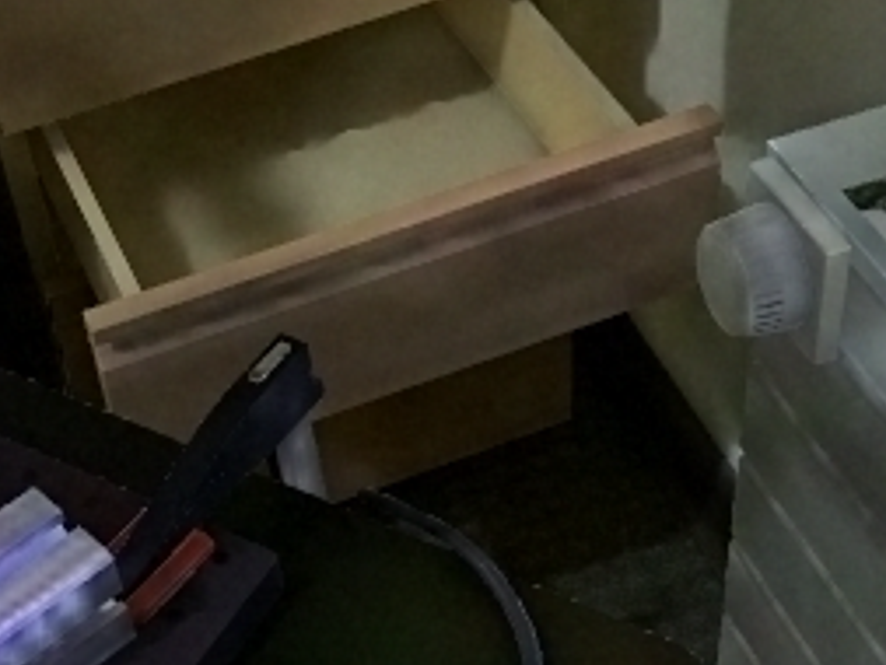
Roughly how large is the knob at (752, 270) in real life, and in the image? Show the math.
Real span ≈ 6.0 cm
Opposite edges: (734, 214), (773, 332)
Span in pixels = √((773 − 734)² + (332 − 214)²) = 124 px
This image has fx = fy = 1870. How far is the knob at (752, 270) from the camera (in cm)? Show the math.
Depth = focal length × real span / span in pixels = 1870 × 6.0 / 124 = 90.5 cm
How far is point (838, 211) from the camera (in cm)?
88.3
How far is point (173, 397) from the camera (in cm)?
108.2
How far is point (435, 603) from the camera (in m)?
0.585
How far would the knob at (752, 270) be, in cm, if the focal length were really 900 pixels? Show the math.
Depth = focal length × real span / span in pixels = 900 × 6.0 / 124 = 43.5 cm
